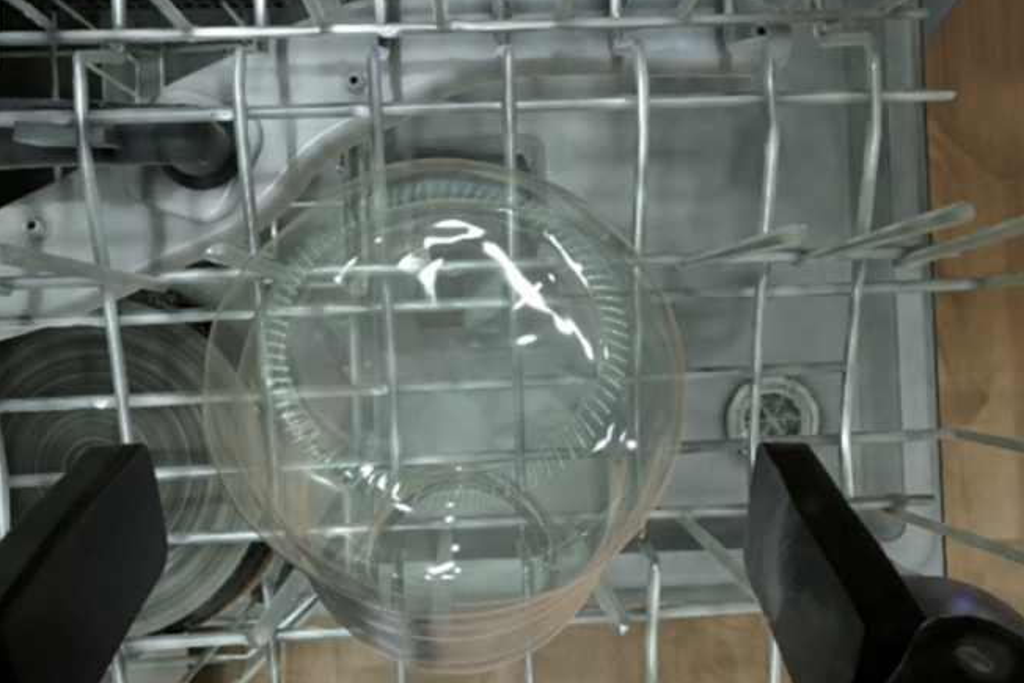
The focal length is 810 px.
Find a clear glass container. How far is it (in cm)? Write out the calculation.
Location: (506, 423)
Edge pixels: (287, 561), (618, 231)
Size in pixels = √((618 − 287)² + (561 − 231)²) = 467 px
True size ≈ 7.0 cm
Depth = focal length × true size / size in pixels = 810 × 7.0 / 467 = 12.1 cm
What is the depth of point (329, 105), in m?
0.244
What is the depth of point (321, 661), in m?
0.848
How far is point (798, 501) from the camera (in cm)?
9.8
